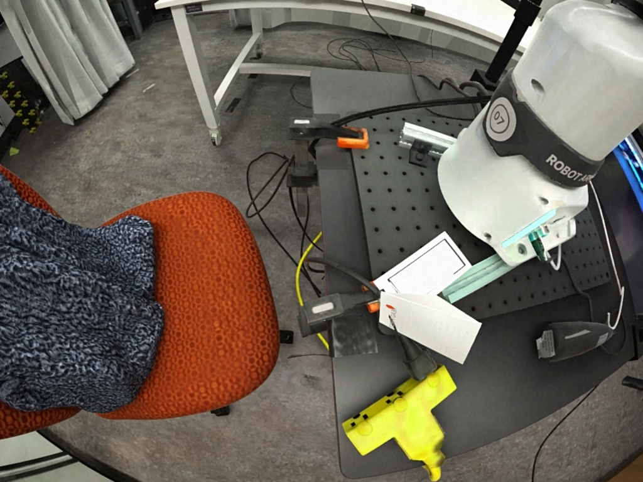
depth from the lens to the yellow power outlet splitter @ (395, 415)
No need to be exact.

About 21 cm

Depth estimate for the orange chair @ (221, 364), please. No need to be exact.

About 48 cm

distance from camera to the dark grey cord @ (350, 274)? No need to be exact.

About 26 cm

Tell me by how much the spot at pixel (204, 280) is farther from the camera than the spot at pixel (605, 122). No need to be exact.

About 46 cm

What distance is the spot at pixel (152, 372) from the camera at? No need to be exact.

About 46 cm

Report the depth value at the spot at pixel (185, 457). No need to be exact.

About 76 cm

